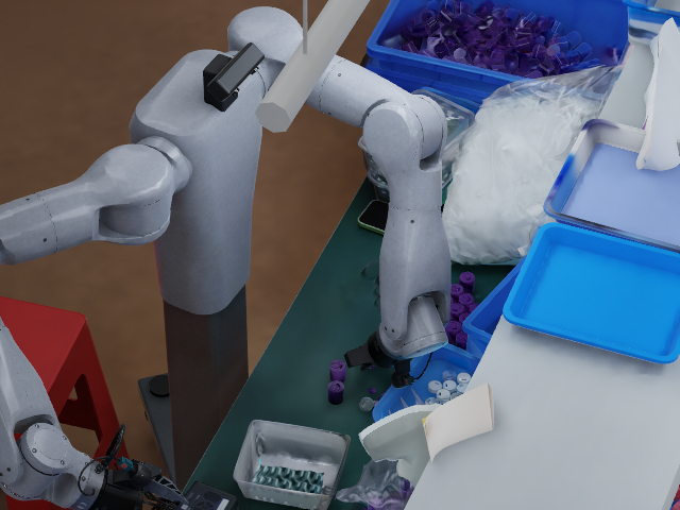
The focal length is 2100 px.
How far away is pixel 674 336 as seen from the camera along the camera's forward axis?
3011 mm

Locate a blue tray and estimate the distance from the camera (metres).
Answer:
(594, 294), 3.079 metres

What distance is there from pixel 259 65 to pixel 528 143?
2.197 ft

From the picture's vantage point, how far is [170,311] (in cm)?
350.4

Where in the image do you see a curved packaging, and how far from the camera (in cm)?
(461, 425), 286.8 cm

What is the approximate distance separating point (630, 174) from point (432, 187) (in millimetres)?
311

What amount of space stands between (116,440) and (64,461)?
121 millimetres

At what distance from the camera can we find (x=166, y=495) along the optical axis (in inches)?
121.19

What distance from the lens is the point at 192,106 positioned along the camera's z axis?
10.463ft

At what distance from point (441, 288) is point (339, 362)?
0.309 m

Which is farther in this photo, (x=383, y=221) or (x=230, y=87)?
(x=383, y=221)

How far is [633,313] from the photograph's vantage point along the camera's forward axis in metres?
3.050

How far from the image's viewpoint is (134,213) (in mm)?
3086

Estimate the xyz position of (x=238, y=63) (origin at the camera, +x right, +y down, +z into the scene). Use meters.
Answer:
(-0.152, -0.288, 3.146)

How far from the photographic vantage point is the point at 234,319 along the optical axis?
3.550 metres

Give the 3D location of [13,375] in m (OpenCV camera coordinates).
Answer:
(-0.458, 0.169, 2.941)

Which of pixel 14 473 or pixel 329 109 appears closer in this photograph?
pixel 14 473

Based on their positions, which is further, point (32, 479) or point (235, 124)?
point (235, 124)

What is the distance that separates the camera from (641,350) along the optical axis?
2.997 metres
